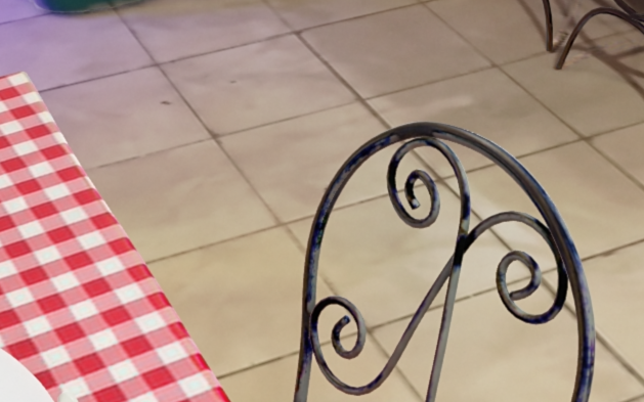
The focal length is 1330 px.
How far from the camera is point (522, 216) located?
945 mm

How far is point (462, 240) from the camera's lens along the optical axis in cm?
98.8

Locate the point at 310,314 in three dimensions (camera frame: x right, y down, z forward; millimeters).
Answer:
(-10, 98, 1144)

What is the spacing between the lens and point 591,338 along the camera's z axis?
916 millimetres

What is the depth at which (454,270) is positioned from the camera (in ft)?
3.270

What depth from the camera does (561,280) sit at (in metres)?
0.928

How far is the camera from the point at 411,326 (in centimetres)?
104.8

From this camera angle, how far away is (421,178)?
1.012m

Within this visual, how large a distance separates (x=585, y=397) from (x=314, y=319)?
28.9 centimetres

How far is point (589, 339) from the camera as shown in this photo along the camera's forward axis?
0.916 meters

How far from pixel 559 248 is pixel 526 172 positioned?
61mm

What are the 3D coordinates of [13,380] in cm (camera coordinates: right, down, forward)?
(-14.6, 8.5, 63.0)

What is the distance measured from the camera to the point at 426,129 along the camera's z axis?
1.004 m

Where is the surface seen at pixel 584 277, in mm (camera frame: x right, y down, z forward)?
(182, 53, 916)

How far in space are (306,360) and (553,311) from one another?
0.946ft
